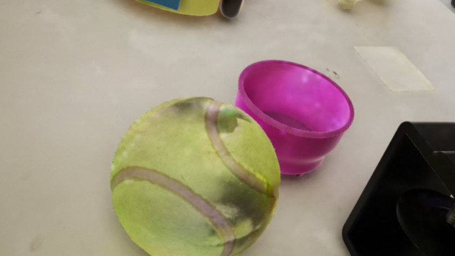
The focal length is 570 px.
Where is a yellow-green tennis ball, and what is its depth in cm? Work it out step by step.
Pixel: (182, 214)
Edge pixels: (113, 158), (276, 205)
Apparent span = sqrt((276 - 113)^2 + (205 - 158)^2) = 170 px
Real span ≈ 5.9 cm
Depth = focal length * real span / apparent span = 570 * 5.9 / 170 = 19.8 cm
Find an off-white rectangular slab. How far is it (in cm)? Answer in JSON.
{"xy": [391, 75], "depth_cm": 38.4}
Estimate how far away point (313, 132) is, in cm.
25.1
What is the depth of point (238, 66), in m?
0.343
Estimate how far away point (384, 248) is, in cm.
25.3
